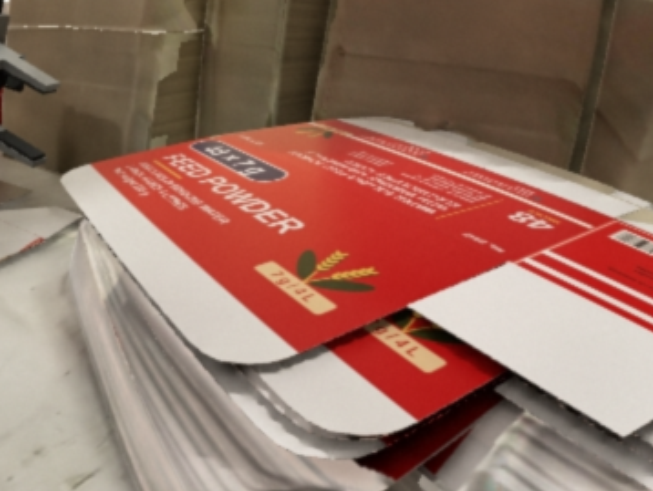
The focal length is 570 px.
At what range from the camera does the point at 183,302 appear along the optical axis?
0.18 m

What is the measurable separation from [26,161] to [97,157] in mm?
122

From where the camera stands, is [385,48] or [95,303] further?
[385,48]

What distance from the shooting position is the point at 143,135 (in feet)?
1.47

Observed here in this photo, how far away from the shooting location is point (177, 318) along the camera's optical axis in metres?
0.17

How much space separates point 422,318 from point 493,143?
0.894 feet

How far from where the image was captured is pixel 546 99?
0.39 metres

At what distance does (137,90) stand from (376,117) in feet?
0.63

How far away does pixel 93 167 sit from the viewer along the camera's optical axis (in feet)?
1.05

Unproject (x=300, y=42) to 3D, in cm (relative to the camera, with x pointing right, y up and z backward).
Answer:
(-2.4, 16.7, -45.5)

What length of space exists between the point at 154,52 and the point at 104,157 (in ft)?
0.34

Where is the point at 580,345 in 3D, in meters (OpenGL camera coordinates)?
(0.076, -0.030, -0.158)

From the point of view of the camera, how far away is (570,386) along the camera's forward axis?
140mm

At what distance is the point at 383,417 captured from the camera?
13.8 centimetres

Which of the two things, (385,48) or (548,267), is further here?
(385,48)

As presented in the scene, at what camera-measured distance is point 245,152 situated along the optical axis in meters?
0.34

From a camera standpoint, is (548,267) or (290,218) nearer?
(548,267)
